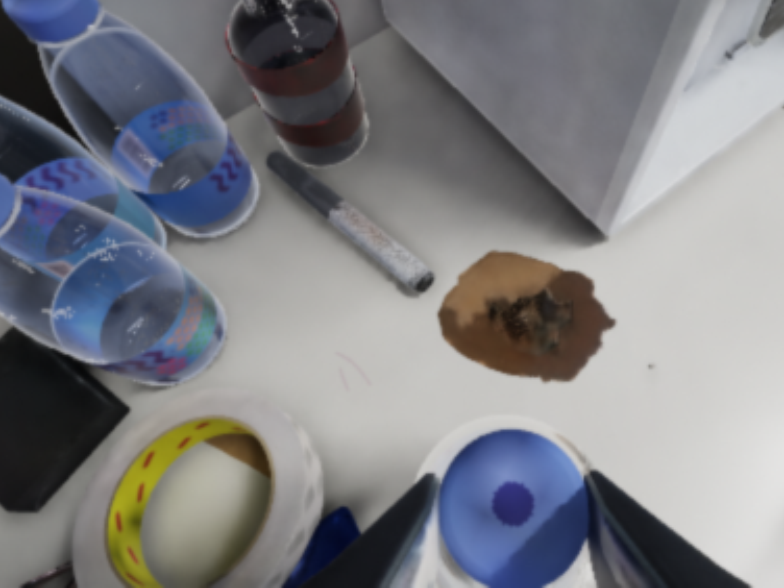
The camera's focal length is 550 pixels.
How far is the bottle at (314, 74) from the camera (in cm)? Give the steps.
Actual size: about 6.0 cm
Endpoints: (252, 93), (352, 64)
Apparent size = sqrt((352 - 252)^2 + (93 - 64)^2) = 104 px
Depth = focal length * actual size / apparent size = 550 * 6.0 / 104 = 31.7 cm
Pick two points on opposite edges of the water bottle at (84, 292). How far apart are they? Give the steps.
Actual size: about 6.2 cm
Endpoints: (56, 349), (120, 221)
Apparent size = sqrt((120 - 56)^2 + (349 - 221)^2) = 143 px
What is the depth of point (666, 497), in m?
0.289
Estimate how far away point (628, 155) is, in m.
0.266
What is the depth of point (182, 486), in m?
0.296
